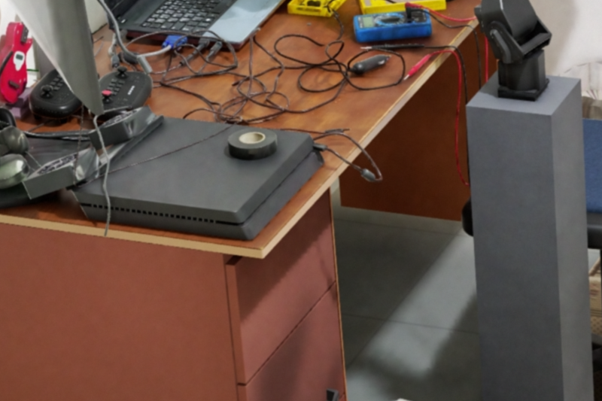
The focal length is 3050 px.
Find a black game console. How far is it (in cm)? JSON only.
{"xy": [214, 202], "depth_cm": 438.5}
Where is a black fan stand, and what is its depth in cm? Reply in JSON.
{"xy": [129, 132], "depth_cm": 458.1}
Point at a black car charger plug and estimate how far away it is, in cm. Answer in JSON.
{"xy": [376, 62], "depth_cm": 486.3}
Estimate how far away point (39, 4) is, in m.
4.375
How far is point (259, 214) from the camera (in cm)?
439.6
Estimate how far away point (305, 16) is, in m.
5.093
